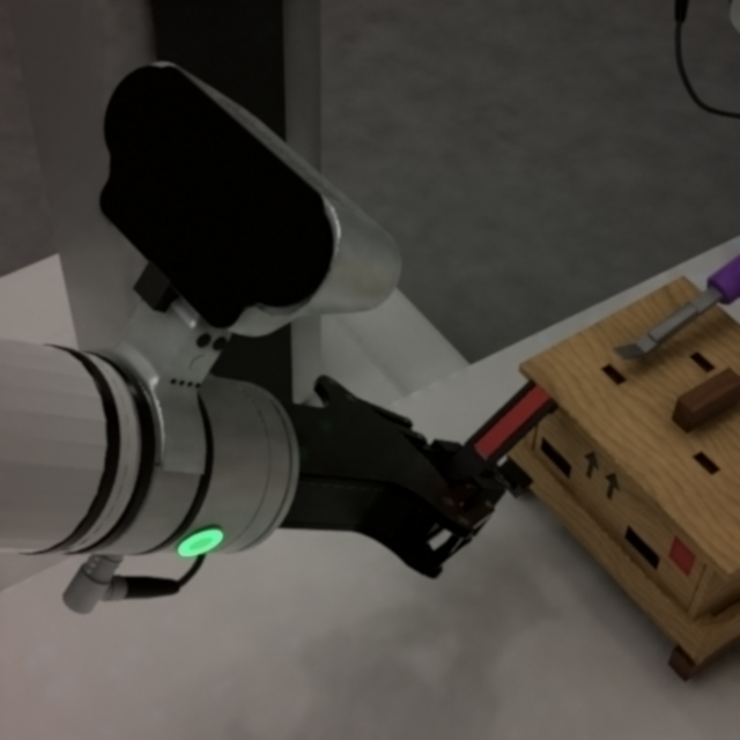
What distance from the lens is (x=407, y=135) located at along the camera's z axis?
1.960 m

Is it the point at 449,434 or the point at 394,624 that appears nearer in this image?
the point at 394,624

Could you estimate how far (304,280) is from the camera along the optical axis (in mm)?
344

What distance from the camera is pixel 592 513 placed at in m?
0.585

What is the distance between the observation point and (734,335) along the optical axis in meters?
0.590

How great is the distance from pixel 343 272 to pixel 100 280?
70.9cm

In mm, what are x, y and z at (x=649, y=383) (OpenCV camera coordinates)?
(118, 6, 571)

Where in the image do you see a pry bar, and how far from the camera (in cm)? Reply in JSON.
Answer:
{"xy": [727, 275], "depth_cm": 57.5}

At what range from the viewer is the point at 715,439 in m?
0.552

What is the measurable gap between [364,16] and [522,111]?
1.070 feet

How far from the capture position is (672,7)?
2184mm

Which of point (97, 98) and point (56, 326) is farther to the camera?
point (56, 326)

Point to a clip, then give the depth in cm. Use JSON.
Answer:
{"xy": [511, 426], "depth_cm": 54.7}

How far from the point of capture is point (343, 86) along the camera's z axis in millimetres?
2031

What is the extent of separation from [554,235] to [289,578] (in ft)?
4.236

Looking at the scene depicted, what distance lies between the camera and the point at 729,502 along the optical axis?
1.747ft

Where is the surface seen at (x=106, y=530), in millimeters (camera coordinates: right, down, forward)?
(-72, 44, 370)

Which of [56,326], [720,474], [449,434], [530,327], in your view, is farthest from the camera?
[530,327]

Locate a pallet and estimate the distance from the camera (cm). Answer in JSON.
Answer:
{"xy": [690, 641], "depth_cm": 55.7}

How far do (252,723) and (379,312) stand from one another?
2.577 ft
